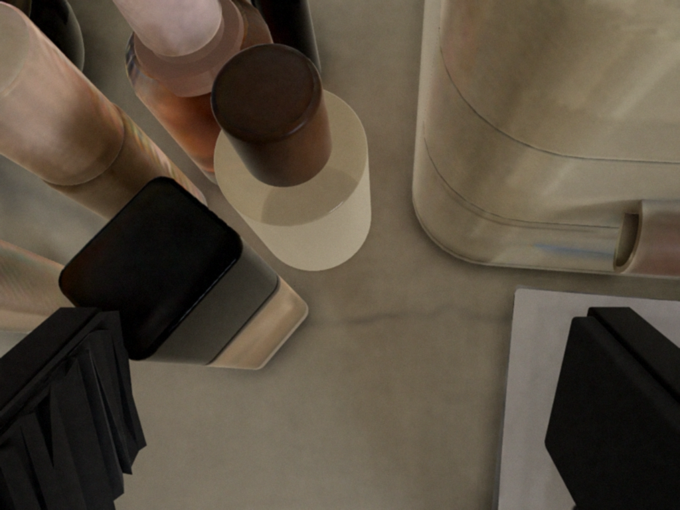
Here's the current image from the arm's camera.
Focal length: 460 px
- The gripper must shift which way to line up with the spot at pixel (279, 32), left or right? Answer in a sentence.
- Relative to the end effector, the spot at pixel (279, 32) falls on the left.
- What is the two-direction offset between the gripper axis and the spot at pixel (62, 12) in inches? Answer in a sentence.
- The planar move that aligns the end effector with the spot at pixel (62, 12) is 5.2 inches left and 2.8 inches up.
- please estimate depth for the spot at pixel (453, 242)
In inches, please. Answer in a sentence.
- Along the camera's viewing axis, the spot at pixel (453, 242) is 7.7 inches out.
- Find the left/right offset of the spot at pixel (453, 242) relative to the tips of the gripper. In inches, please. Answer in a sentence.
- Lining my fingers up with the spot at pixel (453, 242) takes a sideways move of 1.9 inches right.
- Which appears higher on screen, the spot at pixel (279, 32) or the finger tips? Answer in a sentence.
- The spot at pixel (279, 32) is higher in the image.
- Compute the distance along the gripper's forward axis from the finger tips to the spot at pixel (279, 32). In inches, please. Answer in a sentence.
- In the gripper's forward direction, the gap from the tips to the spot at pixel (279, 32) measures 6.1 inches.
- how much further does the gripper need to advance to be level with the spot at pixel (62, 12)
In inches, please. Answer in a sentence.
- Projected onto the approach axis, the distance from the fingertips to the spot at pixel (62, 12) comes to 7.3 inches.
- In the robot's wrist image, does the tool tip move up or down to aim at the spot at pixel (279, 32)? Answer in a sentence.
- In the camera picture, the vertical way to aim at the spot at pixel (279, 32) is up.
